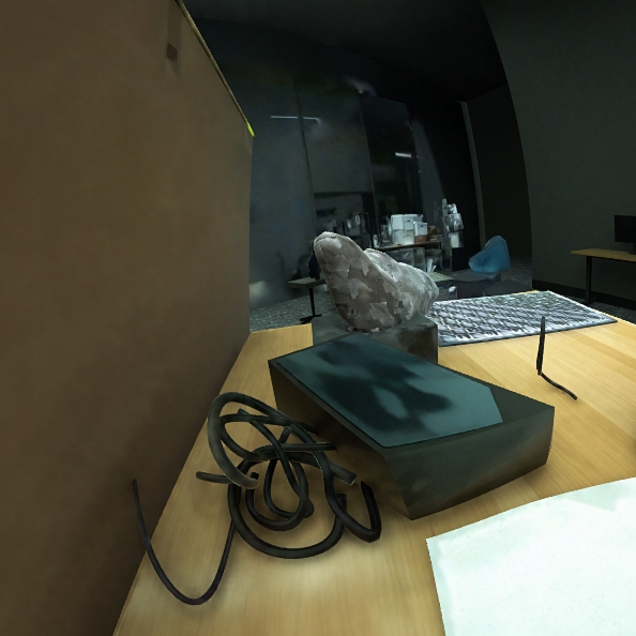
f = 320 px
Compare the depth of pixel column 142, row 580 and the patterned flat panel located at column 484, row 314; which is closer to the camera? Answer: Pixel column 142, row 580
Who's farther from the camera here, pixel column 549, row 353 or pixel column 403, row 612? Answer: Pixel column 549, row 353
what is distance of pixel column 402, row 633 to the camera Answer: 82mm
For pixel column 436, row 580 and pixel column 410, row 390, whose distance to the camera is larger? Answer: Pixel column 410, row 390
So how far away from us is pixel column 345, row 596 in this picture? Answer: 106mm
